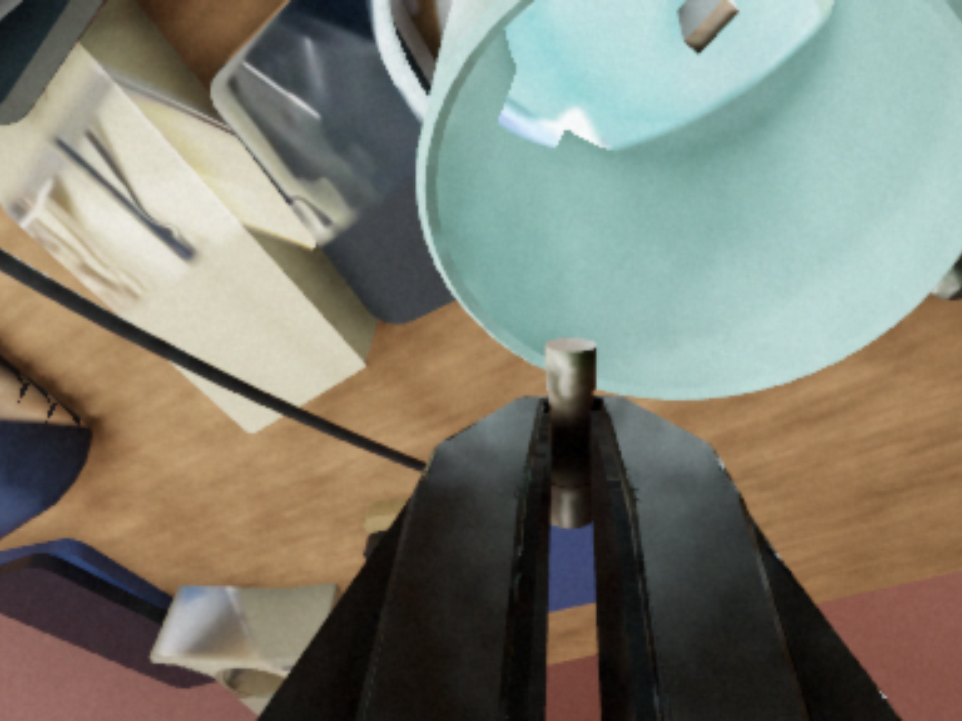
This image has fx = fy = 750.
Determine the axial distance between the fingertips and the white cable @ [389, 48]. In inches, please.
4.5 inches from the fingertips.
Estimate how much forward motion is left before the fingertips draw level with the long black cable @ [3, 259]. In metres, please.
0.061 metres more.
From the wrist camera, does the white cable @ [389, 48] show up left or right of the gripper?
Should be left.
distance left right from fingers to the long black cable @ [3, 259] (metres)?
It's 0.102 metres to the left.
